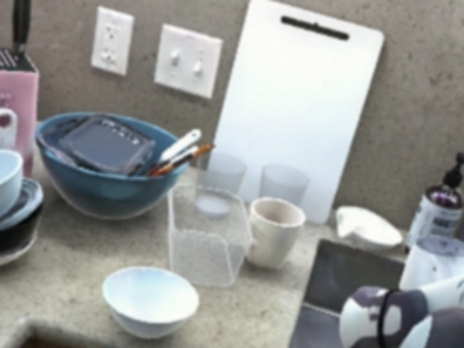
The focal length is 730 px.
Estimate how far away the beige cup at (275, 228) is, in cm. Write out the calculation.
Physical size ≈ 12.2 cm
Opposite edges: (274, 269), (277, 199)
Size in pixels = √((277 − 274)² + (269 − 199)²) = 70 px
Depth = focal length × physical size ÷ size in pixels = 730 × 12.2 ÷ 70 = 127.2 cm
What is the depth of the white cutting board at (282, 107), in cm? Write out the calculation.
Physical size ≈ 25.1 cm
Opposite edges: (227, 91), (356, 130)
Size in pixels = √((356 − 227)² + (130 − 91)²) = 135 px
Depth = focal length × physical size ÷ size in pixels = 730 × 25.1 ÷ 135 = 135.7 cm
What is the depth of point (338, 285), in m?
1.41
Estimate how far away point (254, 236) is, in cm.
118.8
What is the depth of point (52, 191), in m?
1.28
